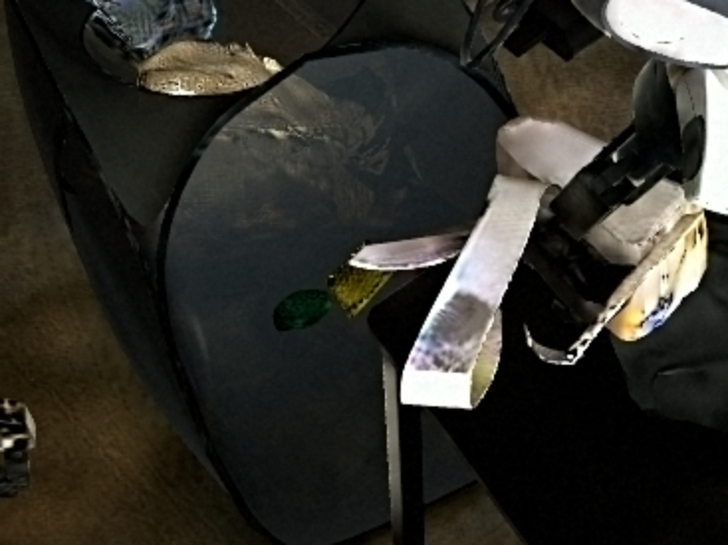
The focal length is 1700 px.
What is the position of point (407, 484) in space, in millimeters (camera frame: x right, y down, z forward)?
(38, 188, 1499)

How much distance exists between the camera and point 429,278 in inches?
53.75

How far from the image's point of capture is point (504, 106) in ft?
4.792

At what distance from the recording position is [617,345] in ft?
3.878

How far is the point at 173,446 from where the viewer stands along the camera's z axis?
186.1 centimetres

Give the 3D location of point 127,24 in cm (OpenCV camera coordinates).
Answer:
(-21.1, -22.1, 155.0)

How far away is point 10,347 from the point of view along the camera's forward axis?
1977 millimetres

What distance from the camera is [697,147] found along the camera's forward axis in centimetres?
84.6

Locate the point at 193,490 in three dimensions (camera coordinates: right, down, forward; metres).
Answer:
(-0.182, 0.233, 1.819)

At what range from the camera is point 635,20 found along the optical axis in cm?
77.1

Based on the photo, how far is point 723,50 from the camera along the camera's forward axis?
0.777 metres

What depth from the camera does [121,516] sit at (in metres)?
1.802
